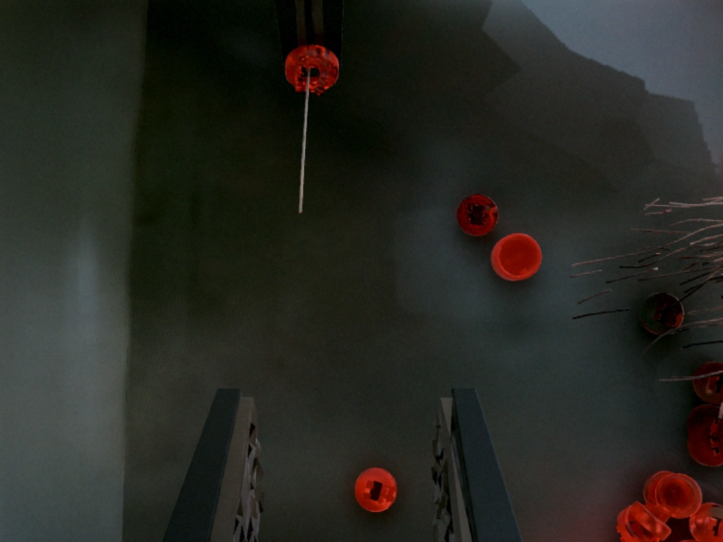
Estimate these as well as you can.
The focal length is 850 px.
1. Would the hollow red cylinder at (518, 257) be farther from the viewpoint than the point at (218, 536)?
Yep
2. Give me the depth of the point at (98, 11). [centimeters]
27.9
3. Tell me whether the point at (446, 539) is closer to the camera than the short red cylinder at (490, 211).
Yep
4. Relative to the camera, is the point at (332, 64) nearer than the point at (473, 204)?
Yep
